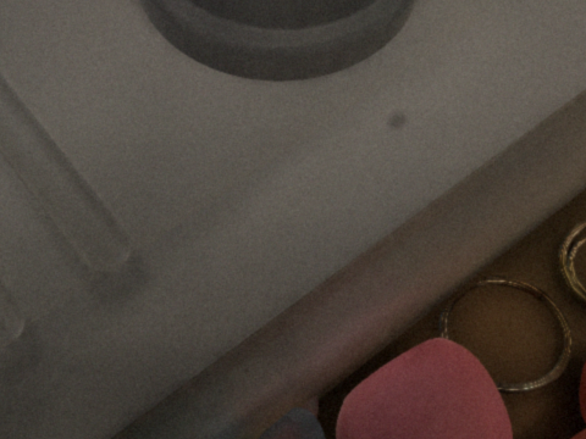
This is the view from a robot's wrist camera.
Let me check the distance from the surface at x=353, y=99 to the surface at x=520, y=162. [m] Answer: Around 0.040 metres.
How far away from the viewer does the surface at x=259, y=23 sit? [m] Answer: Close to 0.121 metres.
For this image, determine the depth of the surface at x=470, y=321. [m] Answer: Around 0.220 metres.
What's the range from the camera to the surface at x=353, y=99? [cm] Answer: Roughly 12.7 centimetres from the viewpoint.
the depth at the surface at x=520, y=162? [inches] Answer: Somewhere near 5.9 inches.
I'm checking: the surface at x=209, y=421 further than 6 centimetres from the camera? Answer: yes
